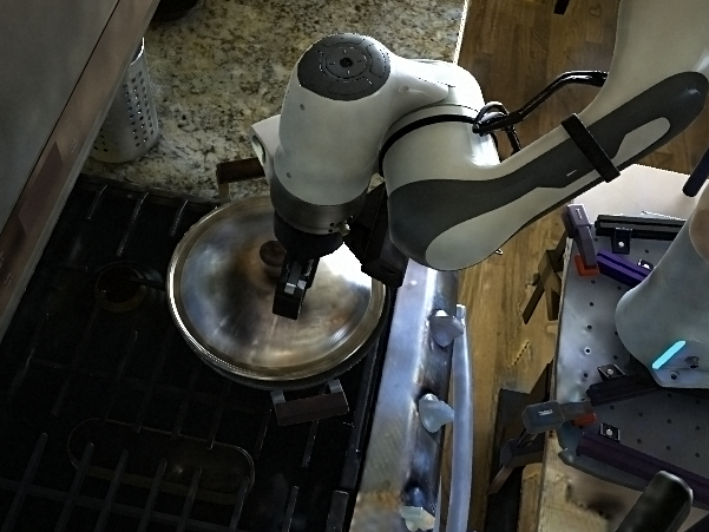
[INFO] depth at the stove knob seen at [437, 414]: 109.7cm
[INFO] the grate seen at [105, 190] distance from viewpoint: 123.4cm
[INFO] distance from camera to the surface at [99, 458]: 104.2cm
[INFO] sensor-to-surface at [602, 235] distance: 136.9cm
